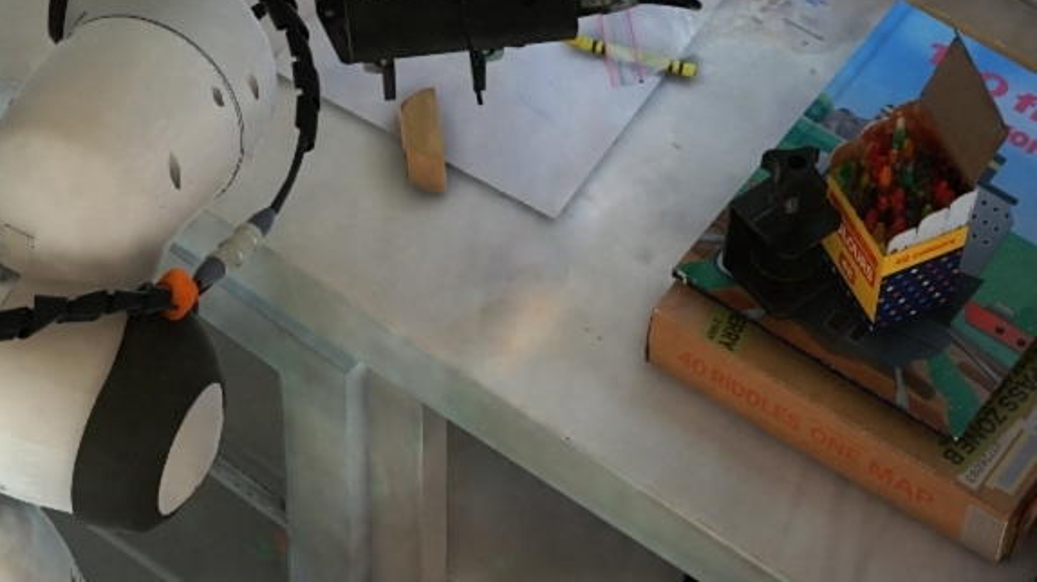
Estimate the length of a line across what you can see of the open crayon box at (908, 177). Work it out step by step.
Actual span: about 9.1 cm
Edge pixels: (832, 151), (975, 201)
Span in the image = sqrt((975 - 832)^2 + (201 - 151)^2) = 151 px
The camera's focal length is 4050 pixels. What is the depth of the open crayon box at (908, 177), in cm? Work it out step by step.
Depth = focal length * actual span / span in the image = 4050 * 9.1 / 151 = 244.1 cm
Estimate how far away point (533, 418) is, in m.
2.451
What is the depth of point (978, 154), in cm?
231.5
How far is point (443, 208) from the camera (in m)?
2.538
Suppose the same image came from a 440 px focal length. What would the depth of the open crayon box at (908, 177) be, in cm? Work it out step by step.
Depth = focal length * actual span / span in the image = 440 * 9.1 / 151 = 26.5 cm
